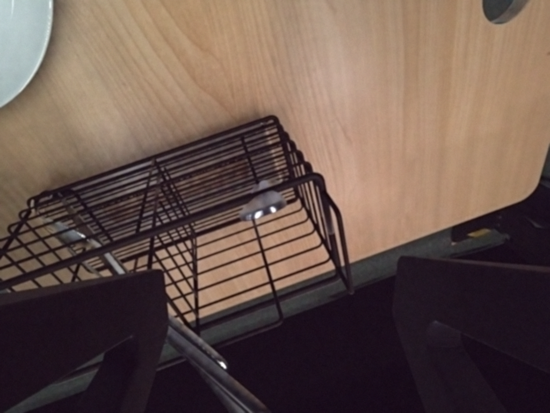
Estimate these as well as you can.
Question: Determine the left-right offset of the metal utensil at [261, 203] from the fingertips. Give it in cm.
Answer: left 0.6

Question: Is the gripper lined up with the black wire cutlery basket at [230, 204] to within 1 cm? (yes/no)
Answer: no

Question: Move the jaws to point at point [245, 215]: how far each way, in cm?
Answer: left 1.0, up 0.7

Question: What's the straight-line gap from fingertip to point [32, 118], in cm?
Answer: 25.7

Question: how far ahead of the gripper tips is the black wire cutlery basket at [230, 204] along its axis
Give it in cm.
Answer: 9.0

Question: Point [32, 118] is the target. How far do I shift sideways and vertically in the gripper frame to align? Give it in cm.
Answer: left 18.0, up 3.7

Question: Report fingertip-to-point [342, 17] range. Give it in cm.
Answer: 24.4

